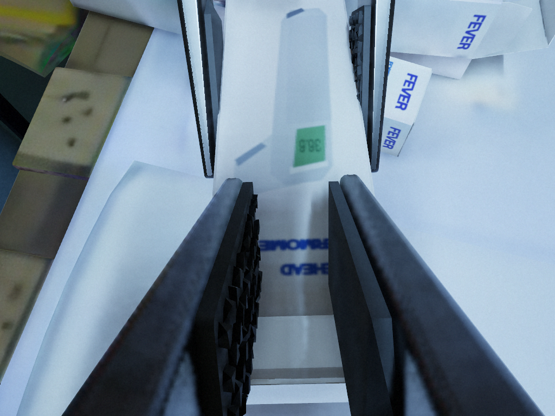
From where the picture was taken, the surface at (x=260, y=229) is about 11.3 cm away.
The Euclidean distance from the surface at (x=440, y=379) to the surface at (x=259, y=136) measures 10.3 cm.
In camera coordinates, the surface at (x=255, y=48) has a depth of 14.8 cm.
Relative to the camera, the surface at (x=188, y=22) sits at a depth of 12.5 cm.
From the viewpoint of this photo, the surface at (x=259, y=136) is 12.8 cm away.
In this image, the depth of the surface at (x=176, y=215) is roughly 28.1 cm.
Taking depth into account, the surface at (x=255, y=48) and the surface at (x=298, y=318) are 9.6 cm apart.
